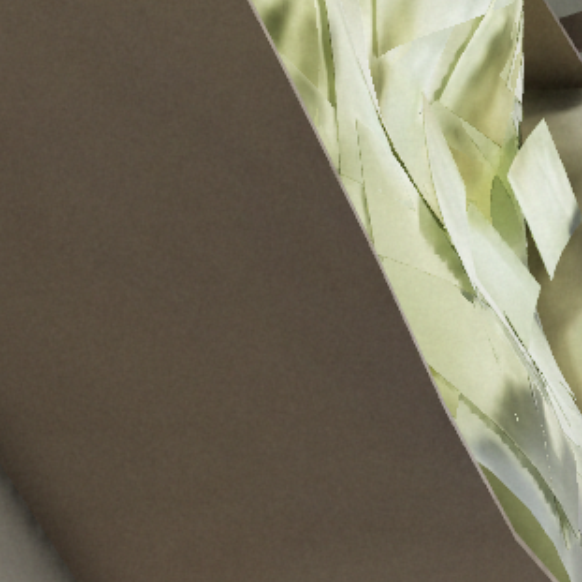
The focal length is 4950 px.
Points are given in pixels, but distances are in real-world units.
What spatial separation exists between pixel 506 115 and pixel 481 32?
1.9 cm

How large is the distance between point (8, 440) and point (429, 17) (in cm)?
10.2

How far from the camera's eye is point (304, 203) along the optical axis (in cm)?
68.8

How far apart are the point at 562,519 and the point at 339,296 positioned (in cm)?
6.2

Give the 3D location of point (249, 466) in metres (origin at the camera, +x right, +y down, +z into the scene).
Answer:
(-0.006, 0.026, 0.731)

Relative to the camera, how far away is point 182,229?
0.70 meters

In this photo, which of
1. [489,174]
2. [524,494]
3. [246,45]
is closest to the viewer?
[246,45]

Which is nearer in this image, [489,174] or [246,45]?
[246,45]

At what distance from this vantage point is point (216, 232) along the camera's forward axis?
2.289ft

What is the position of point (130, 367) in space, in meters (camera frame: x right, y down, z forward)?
(-0.024, 0.011, 0.723)

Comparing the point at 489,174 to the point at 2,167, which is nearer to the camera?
the point at 2,167

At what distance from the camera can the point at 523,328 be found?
0.77 metres

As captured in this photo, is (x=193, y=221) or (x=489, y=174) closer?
(x=193, y=221)

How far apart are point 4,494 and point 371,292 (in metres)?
0.08

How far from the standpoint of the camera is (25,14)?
680 millimetres

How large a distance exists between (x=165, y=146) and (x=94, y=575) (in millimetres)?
101

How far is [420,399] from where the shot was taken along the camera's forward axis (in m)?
0.71

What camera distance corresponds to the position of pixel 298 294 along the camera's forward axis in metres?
0.70

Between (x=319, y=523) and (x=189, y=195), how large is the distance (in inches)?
2.62

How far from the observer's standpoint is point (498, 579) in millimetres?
737

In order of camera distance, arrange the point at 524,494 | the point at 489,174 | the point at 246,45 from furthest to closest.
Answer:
1. the point at 489,174
2. the point at 524,494
3. the point at 246,45

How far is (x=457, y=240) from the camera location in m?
0.75

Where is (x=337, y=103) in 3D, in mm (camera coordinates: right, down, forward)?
(7, -27, 725)
